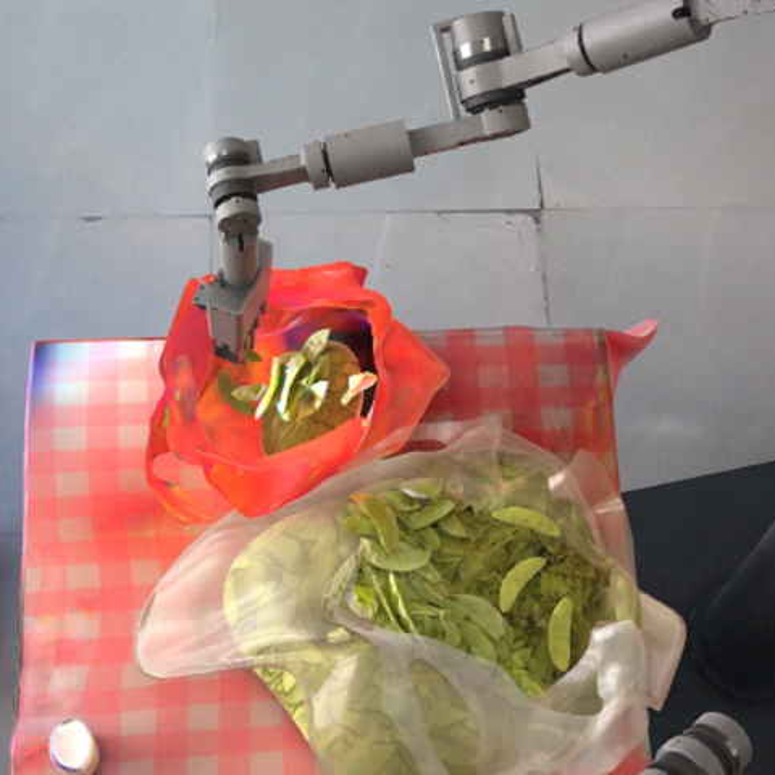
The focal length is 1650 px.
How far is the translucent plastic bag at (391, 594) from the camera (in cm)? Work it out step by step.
Actual span ≈ 57.5 cm
Endpoints: (150, 594), (649, 594)
Apparent span = 649 - 150 = 499 px
Depth = focal length · actual span / apparent span = 1650 · 57.5 / 499 = 190.1 cm
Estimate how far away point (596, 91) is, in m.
3.136
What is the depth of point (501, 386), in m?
2.079
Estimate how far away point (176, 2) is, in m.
3.162
